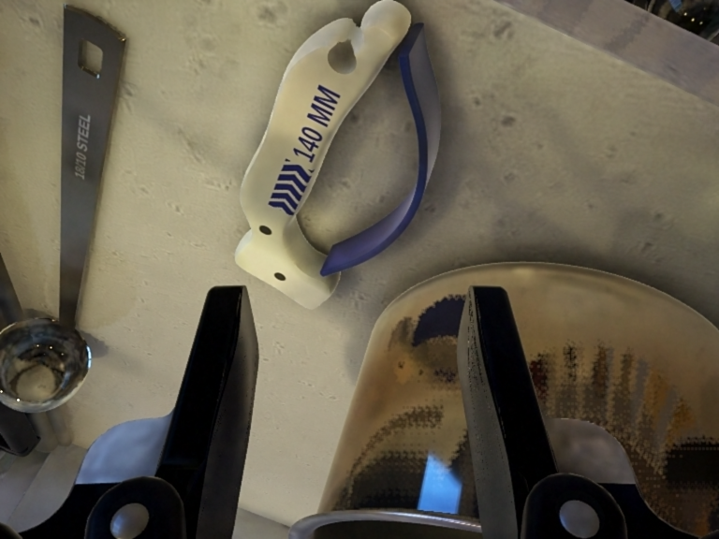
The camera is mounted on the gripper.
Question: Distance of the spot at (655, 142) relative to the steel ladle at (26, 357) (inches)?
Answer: approximately 15.3 inches

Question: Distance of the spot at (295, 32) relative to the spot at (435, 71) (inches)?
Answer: approximately 1.7 inches

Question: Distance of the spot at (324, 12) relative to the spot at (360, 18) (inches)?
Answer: approximately 0.4 inches

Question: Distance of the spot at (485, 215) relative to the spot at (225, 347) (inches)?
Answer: approximately 5.3 inches

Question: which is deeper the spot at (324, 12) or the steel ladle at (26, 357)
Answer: the steel ladle at (26, 357)

